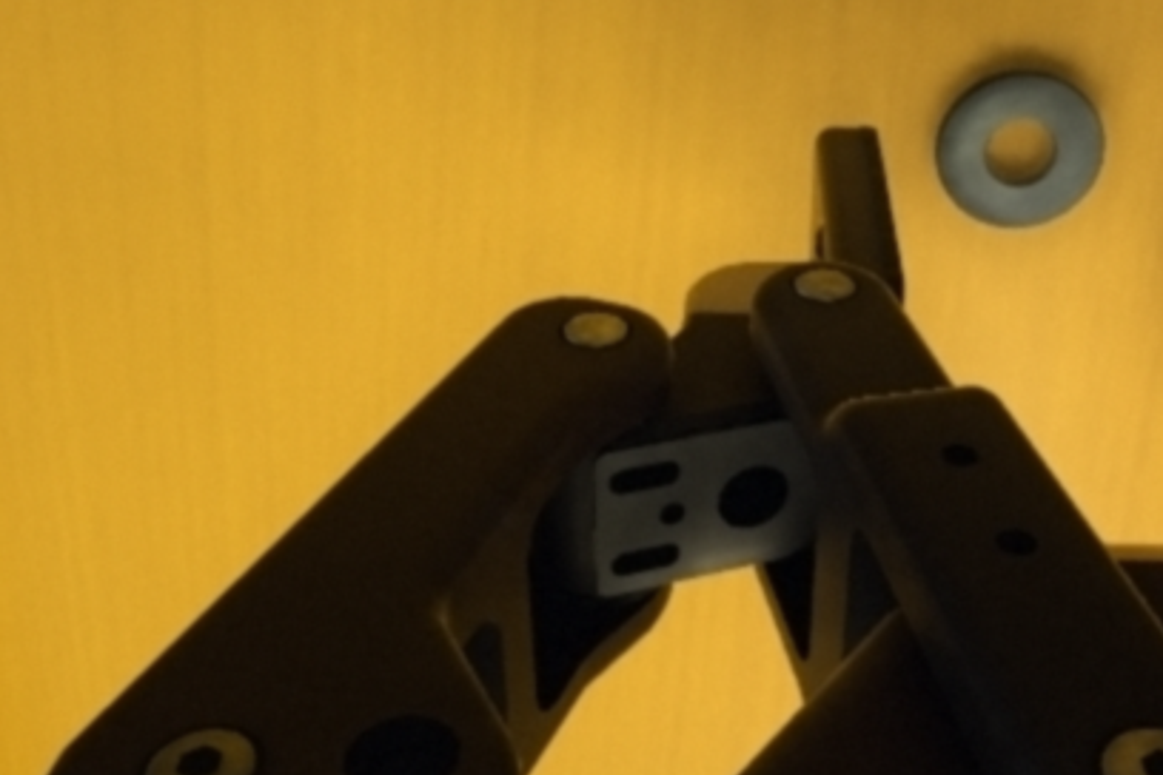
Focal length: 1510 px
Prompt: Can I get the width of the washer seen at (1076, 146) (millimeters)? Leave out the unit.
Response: 20

